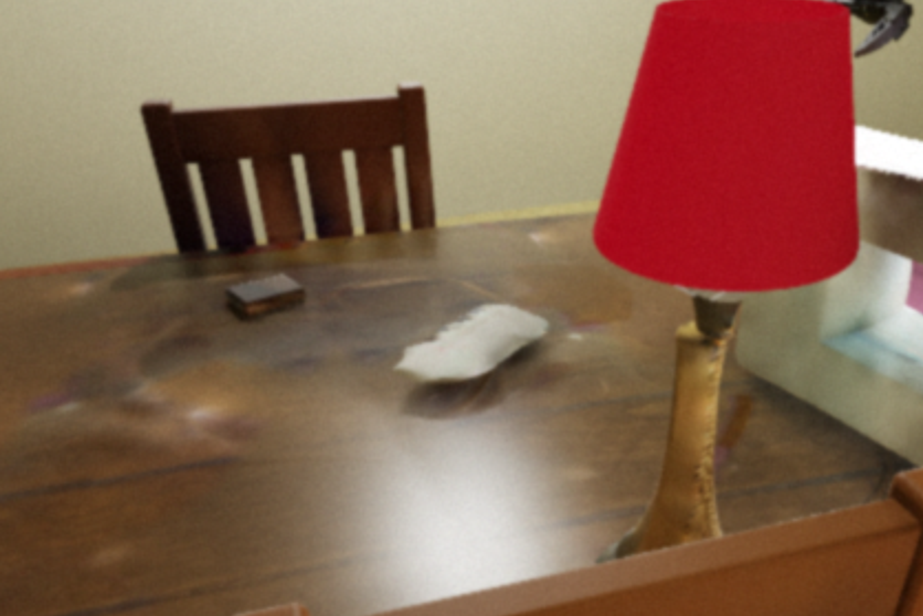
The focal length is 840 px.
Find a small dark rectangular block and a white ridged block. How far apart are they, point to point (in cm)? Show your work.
Small dark rectangular block: pixel (243, 294), depth: about 119.5 cm
White ridged block: pixel (508, 330), depth: about 103.7 cm
Offset across the image: about 39.0 cm
Depth offset = 119.5 - 103.7 = 15.8 cm
Distance = sqrt(offset across the image^2 + depth offset^2) = sqrt(39.0^2 + 15.8^2) = 42.1 cm
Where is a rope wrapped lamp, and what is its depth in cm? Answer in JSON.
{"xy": [701, 135], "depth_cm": 46.4}
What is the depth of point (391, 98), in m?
1.359
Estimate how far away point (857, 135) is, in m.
0.888
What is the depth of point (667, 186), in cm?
48.2
